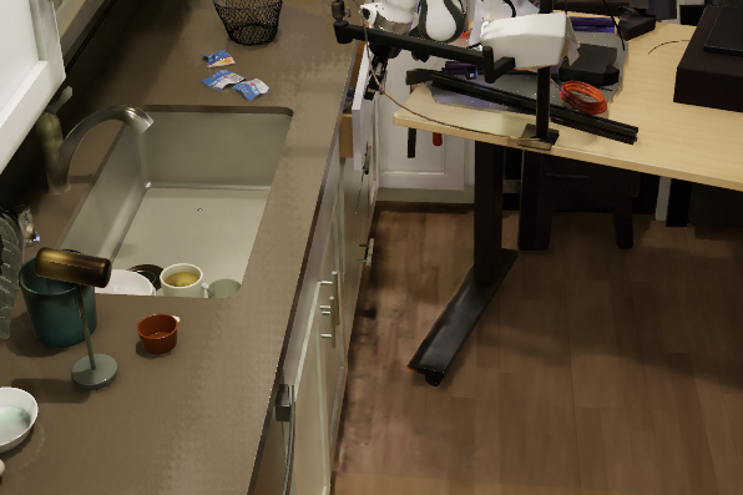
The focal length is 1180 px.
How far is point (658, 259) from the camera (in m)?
3.61
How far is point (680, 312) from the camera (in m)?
3.39
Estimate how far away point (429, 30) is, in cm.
256.9
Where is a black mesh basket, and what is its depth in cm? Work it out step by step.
Location: (227, 25)
Opposite edges: (224, 25), (281, 9)
Apparent span = √((281 − 224)² + (25 − 9)²) = 59 px
Real span ≈ 15.6 cm
Distance from the camera = focal length × real span ÷ apparent span = 1180 × 15.6 ÷ 59 = 312.0 cm
